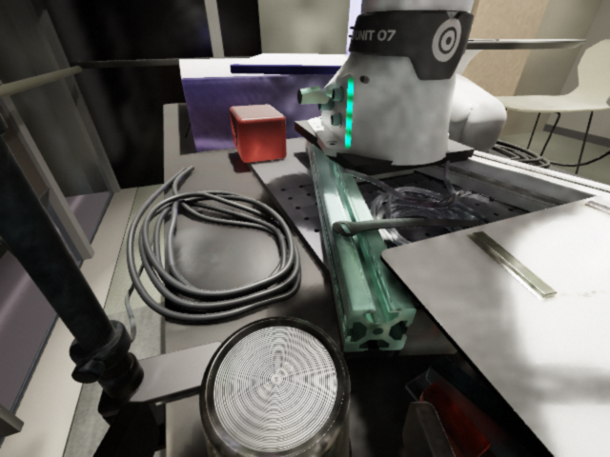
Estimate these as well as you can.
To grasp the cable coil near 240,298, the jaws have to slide left.
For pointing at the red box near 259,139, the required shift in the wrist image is up.
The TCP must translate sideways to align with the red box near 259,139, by 2.4 inches to the left.
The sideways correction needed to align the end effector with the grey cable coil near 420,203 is 4.7 inches to the right.
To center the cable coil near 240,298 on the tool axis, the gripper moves 1.6 inches to the left and 1.6 inches down.
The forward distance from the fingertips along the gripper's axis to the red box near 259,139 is 14.7 inches.
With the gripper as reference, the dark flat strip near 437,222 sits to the right.
